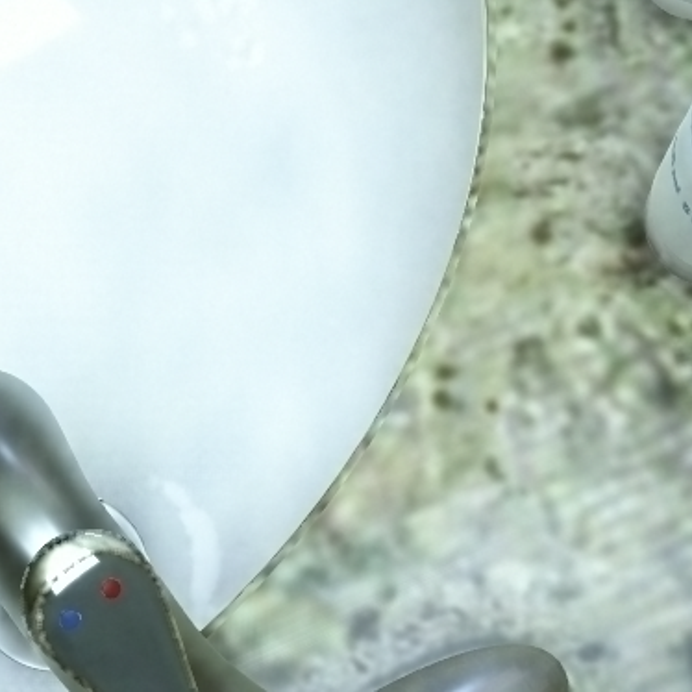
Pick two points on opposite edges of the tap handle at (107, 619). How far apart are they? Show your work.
Physical size ~ 2.8 cm
Opposite edges: (36, 643), (168, 599)
Size in the image = sqrt((168 - 36)**2 + (643 - 599)**2) = 139 px
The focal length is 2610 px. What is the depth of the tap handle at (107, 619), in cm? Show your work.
Distance from the camera = focal length * physical size / size in the image = 2610 * 2.8 / 139 = 52.6 cm
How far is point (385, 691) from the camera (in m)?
0.654
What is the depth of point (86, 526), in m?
0.591
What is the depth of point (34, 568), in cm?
52.0
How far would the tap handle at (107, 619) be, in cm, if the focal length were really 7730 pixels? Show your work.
Distance from the camera = focal length * physical size / size in the image = 7730 * 2.8 / 139 = 155.7 cm
